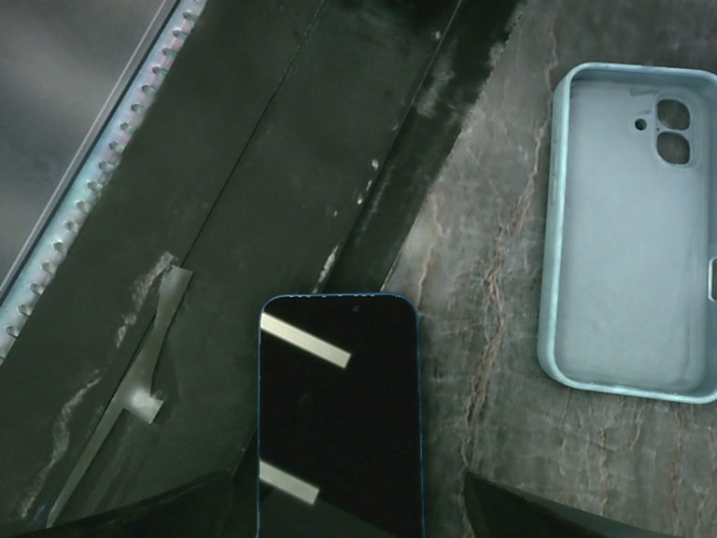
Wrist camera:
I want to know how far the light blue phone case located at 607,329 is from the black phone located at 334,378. About 12.7 cm
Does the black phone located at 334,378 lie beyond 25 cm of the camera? No
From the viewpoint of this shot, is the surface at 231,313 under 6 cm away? No
